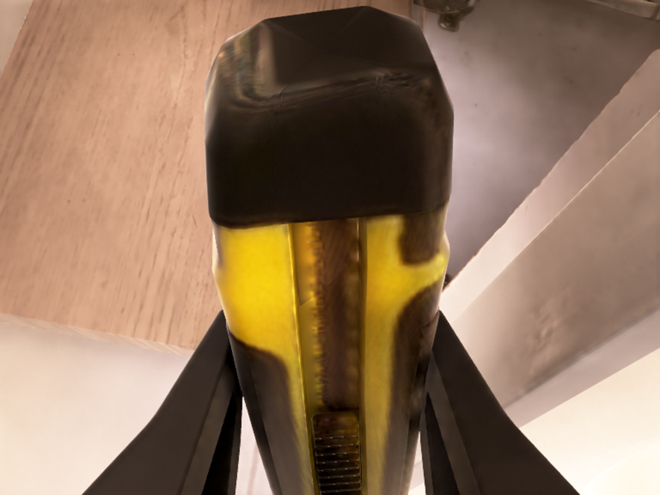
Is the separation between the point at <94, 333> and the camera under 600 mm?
Yes
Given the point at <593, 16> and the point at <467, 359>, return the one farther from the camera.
point at <593, 16>
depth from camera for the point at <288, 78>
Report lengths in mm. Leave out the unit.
82
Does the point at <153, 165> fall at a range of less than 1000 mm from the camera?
Yes
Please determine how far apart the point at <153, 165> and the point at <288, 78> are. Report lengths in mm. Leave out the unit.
352
